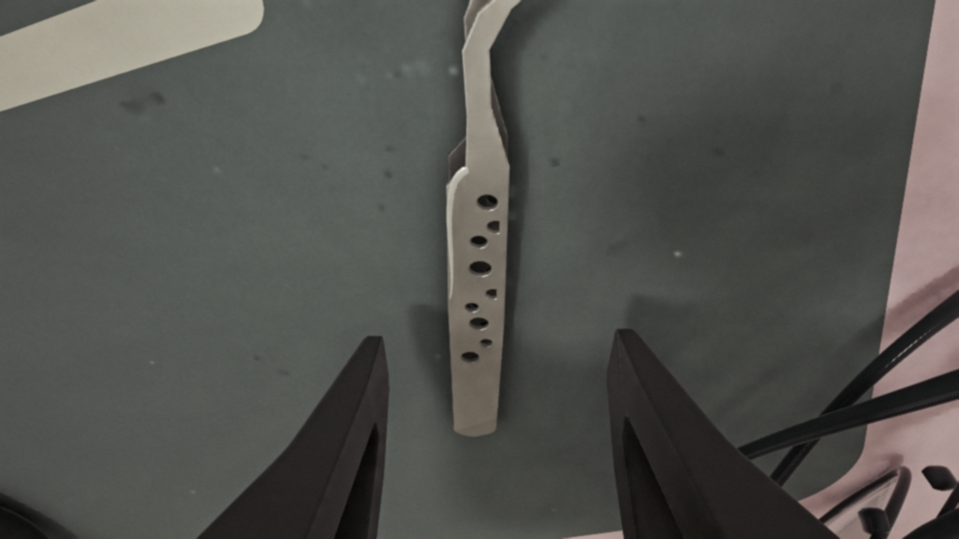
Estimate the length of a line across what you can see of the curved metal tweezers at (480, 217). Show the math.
Actual span ≈ 1.0 cm
Edge pixels: (446, 215), (507, 219)
Span in pixels = √((507 − 446)² + (219 − 215)²) = 61 px
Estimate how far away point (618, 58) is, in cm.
9.9
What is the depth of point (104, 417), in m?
0.163
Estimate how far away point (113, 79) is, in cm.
10.1
